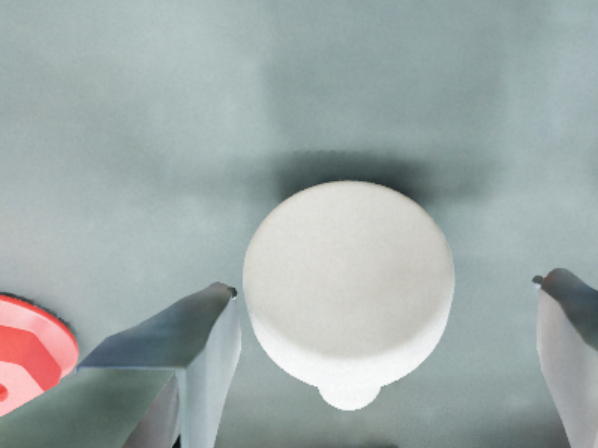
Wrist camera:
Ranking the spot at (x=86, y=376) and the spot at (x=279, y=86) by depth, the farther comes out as the spot at (x=279, y=86).
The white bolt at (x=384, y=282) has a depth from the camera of 4.5 in.
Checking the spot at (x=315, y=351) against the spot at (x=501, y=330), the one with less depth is the spot at (x=315, y=351).
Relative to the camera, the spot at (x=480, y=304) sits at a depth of 6.1 in.
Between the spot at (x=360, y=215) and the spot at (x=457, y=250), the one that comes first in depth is the spot at (x=360, y=215).
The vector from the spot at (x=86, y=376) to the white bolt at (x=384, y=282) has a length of 1.8 in.
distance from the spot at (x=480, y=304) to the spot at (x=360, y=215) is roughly 1.9 in
